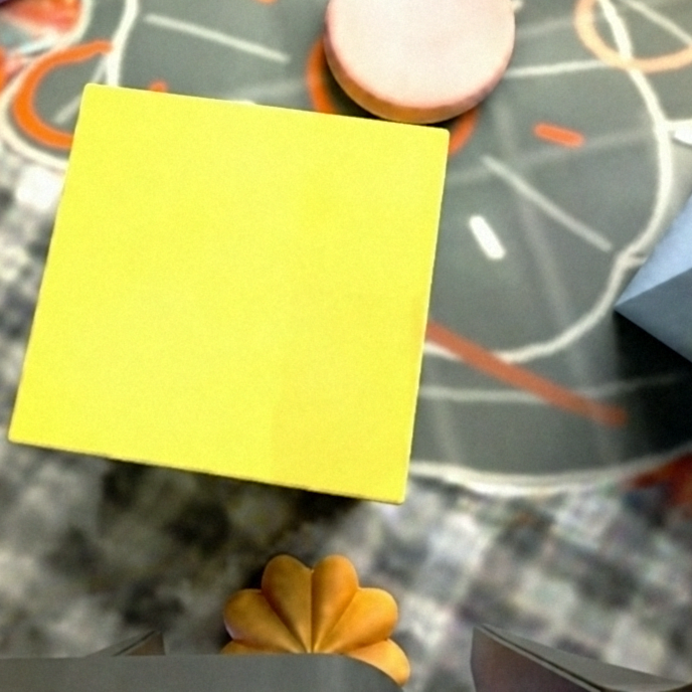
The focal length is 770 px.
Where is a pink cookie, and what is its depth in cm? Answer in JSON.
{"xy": [425, 7], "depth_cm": 18.2}
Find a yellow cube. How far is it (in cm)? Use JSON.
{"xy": [263, 293], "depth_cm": 12.0}
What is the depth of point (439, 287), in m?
0.178
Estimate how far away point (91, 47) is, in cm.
19.5
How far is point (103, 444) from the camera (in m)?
0.117
